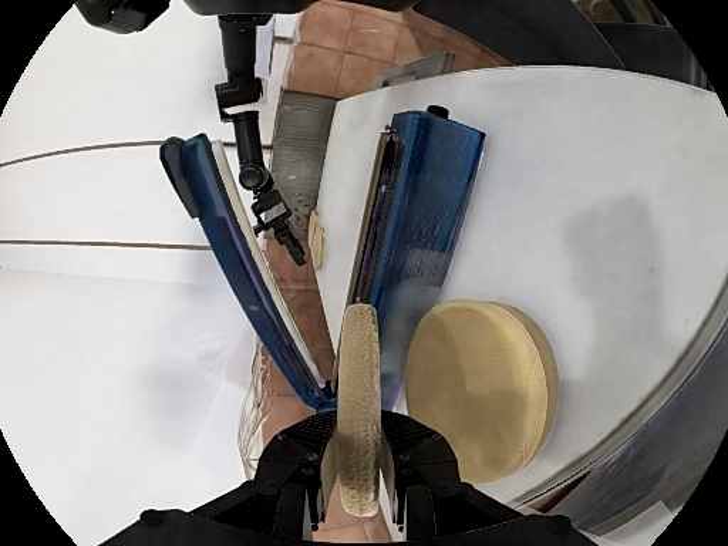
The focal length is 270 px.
Between the spot at pixel x=440, y=461 and the yellow dough disc at x=359, y=377, the nearer to the camera turns out to be the spot at pixel x=440, y=461.
The spot at pixel x=248, y=78 is more remote from the camera than the spot at pixel x=424, y=297 by 0.28 meters.
The vector from the spot at pixel x=536, y=337 to the spot at pixel x=347, y=376 has a length of 0.12 meters.
Seen from the camera, the spot at pixel x=347, y=376 lies at a depth of 0.11 meters.
Relative to the camera, the spot at pixel x=536, y=337 sits at a depth of 0.14 meters.
The camera sees the spot at pixel x=441, y=394 at a depth of 0.19 meters.
The camera sees the spot at pixel x=545, y=341 at a depth of 0.14 meters.
